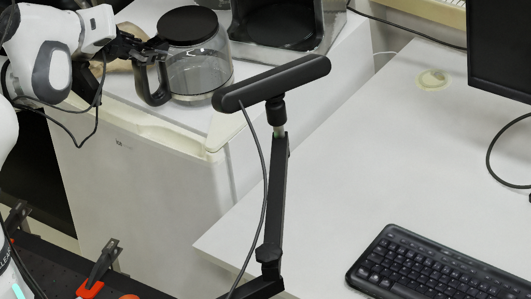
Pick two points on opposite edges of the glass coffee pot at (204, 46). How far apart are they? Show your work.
Physical span ≈ 19.5 cm
Opposite edges: (174, 8), (189, 108)
Apparent span = √((189 - 174)² + (108 - 8)²) = 101 px
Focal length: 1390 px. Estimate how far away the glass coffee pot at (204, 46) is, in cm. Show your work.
Distance = focal length · physical span / apparent span = 1390 · 19.5 / 101 = 268.4 cm
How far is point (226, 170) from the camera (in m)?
2.644
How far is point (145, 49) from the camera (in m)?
2.574
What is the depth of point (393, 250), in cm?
249.0
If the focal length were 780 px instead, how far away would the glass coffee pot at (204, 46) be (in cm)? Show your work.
Distance = focal length · physical span / apparent span = 780 · 19.5 / 101 = 150.6 cm
